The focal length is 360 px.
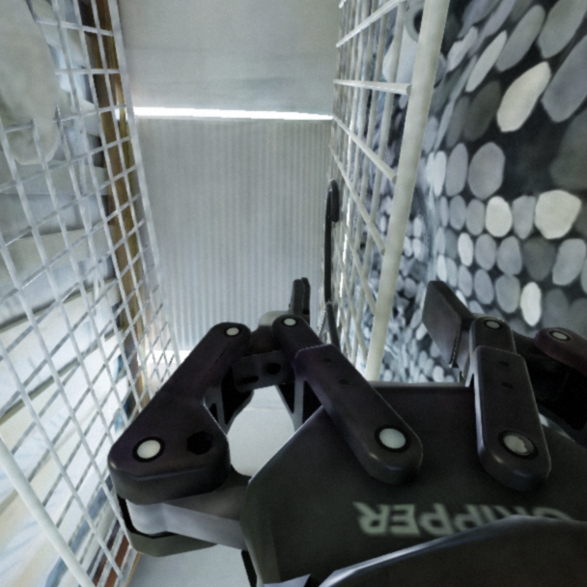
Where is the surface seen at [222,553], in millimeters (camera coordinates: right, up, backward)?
(-232, -851, -1198)

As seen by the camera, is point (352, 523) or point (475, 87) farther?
point (475, 87)

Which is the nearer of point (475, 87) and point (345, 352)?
point (345, 352)

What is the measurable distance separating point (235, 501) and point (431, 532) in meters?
0.037

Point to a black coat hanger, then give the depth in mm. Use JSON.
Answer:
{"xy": [325, 321], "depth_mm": 303}

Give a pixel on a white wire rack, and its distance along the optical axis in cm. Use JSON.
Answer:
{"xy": [438, 13], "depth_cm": 9.8}

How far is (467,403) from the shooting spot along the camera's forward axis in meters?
0.091

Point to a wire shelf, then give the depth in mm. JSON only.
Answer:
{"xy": [5, 459], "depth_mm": 199}

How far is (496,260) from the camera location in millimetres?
296

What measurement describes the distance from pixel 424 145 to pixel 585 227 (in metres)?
0.287

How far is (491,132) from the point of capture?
28.5 centimetres

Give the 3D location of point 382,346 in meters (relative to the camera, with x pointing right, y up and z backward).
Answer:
(0.038, -0.023, -0.156)

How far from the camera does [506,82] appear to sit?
277 mm

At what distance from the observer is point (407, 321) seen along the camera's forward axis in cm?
54.6

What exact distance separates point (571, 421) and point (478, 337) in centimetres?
3.8

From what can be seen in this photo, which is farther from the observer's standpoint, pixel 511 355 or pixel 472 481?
pixel 511 355

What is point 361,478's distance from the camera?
71mm

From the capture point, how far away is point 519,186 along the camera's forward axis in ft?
0.855

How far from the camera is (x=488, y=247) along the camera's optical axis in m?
0.302

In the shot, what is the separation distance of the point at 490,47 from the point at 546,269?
0.217 m
